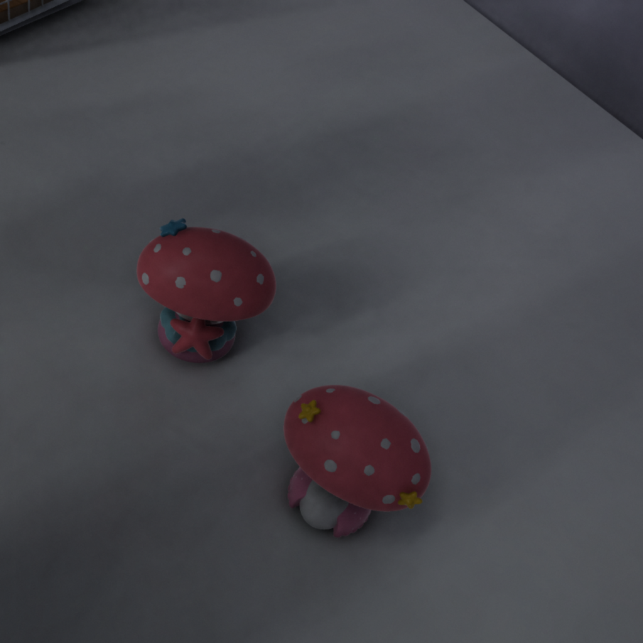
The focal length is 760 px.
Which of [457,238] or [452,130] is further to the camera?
[452,130]

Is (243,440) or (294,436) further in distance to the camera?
(243,440)

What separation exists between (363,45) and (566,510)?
34.9 cm

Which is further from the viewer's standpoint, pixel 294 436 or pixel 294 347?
pixel 294 347

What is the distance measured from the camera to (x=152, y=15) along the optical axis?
0.49 meters

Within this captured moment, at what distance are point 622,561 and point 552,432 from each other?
61 mm

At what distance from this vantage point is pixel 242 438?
300mm

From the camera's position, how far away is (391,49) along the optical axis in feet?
1.75

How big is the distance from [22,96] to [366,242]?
19.7cm

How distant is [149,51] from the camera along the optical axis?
18.04 inches

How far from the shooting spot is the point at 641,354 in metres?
0.39

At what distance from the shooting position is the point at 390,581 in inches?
10.88

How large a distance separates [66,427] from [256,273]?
9.1cm

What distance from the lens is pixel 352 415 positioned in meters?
0.25

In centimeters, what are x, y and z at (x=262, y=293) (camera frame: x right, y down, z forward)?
(-2.3, -1.1, 29.4)

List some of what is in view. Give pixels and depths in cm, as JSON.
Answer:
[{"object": "pink mushroom toy", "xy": [335, 439], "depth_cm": 24.8}]

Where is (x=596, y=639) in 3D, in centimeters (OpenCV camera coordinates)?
(10.1, 11.7, 28.1)

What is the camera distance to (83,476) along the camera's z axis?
274mm
